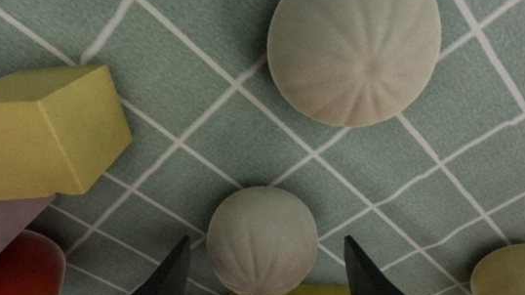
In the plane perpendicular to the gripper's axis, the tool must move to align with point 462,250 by 0.111 metres right and 0.018 metres down.
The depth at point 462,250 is 0.143 metres.
